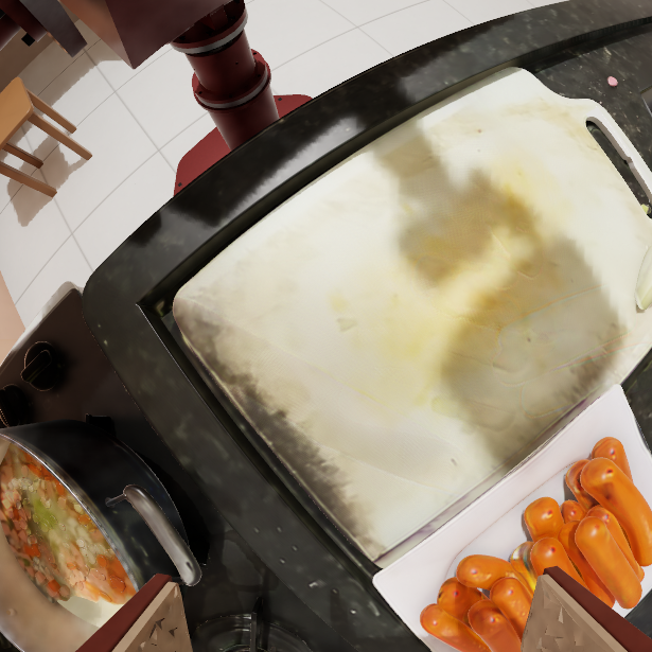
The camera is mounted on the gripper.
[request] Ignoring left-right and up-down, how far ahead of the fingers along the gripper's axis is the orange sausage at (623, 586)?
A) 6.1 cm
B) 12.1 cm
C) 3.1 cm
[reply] B) 12.1 cm
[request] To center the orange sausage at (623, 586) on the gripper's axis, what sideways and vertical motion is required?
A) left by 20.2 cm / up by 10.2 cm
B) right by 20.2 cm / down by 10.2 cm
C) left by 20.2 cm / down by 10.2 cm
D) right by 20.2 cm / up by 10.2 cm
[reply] B) right by 20.2 cm / down by 10.2 cm
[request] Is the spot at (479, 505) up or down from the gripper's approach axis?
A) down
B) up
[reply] A) down
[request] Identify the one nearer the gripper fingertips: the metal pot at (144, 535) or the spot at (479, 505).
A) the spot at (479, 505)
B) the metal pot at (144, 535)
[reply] A) the spot at (479, 505)
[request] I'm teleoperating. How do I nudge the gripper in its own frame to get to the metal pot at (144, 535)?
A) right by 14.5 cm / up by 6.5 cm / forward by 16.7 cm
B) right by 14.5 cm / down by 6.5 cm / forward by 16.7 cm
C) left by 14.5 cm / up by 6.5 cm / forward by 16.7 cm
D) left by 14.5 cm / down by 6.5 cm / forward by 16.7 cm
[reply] D) left by 14.5 cm / down by 6.5 cm / forward by 16.7 cm
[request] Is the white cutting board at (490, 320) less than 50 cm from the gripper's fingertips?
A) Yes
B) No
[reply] A) Yes
